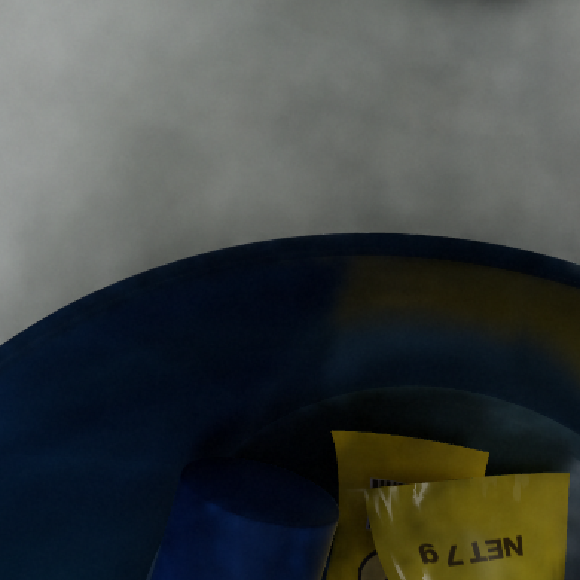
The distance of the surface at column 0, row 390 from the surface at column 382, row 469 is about 7 centimetres.
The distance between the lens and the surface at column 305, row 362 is 14 centimetres.
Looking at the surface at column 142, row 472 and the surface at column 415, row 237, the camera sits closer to the surface at column 415, row 237.
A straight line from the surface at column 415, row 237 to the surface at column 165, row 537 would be 8 centimetres long.
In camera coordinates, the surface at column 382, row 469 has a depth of 16 centimetres.
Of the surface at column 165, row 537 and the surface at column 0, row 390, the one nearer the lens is the surface at column 0, row 390.
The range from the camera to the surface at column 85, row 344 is 12 centimetres.
